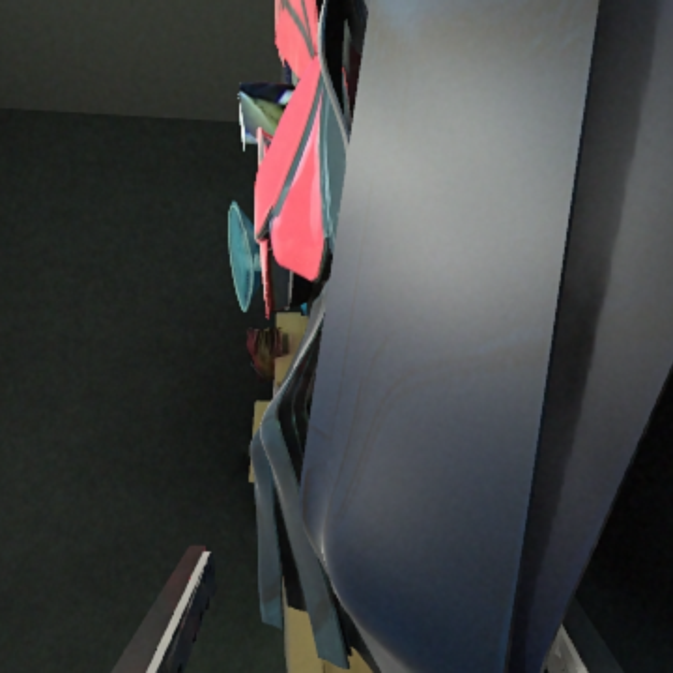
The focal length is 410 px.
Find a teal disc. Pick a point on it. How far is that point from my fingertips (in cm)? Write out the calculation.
Where the fingertips would meet: at (365, 571), depth ≈ 11.7 cm
Teal disc: at (243, 249), depth ≈ 119.3 cm
Forward = object depth - fingertip depth = 119.3 - 11.7 = 107.6 cm
Right of the fingertips ≈ -34.1 cm
Down from the fingertips ≈ -31.9 cm
Straight-line distance = √(forward² + right² + down²) = √(107.6² + (-34.1)² + (-31.9)²) = 117.3 cm
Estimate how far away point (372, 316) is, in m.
0.121
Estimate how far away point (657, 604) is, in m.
0.102
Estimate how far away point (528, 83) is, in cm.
8.3
